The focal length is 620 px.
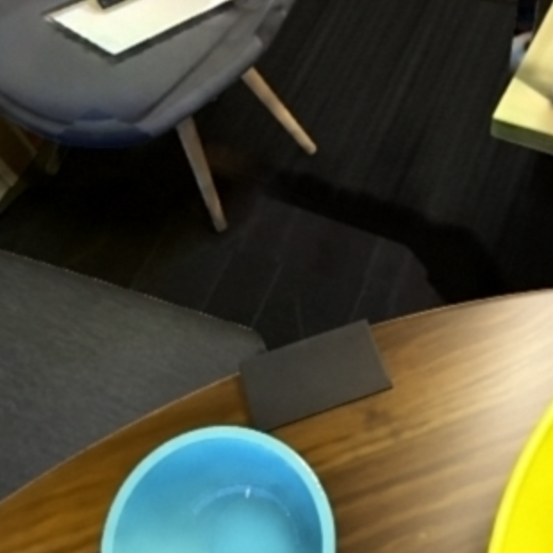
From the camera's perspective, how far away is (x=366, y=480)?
0.633 feet

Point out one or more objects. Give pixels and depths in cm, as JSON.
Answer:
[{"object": "white board", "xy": [120, 20], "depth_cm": 129.3}]

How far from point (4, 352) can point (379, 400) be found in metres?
0.988

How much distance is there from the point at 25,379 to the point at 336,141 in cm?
100.0

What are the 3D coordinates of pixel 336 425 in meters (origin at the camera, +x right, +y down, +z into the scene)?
(0.021, 0.051, 0.205)

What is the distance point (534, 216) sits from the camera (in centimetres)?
144.9

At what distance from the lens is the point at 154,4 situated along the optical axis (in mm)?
1305

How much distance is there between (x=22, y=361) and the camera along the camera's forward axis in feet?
3.481

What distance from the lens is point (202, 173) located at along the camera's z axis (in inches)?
56.41

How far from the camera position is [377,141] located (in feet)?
5.479

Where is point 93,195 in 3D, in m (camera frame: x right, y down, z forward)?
(-0.446, -0.189, 1.752)

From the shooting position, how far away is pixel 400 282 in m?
1.425

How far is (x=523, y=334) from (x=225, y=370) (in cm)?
80.7

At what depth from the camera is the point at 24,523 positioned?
213mm
